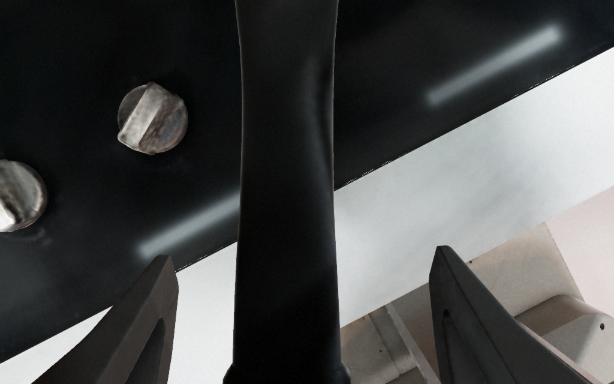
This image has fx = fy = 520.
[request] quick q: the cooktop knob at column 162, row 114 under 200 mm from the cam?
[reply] No
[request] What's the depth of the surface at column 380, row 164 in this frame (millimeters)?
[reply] 312
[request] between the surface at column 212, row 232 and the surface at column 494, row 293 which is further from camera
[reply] surface at column 494, row 293
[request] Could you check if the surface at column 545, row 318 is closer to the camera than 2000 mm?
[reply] Yes
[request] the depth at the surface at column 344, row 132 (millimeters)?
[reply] 311
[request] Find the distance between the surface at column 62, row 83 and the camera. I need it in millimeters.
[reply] 307
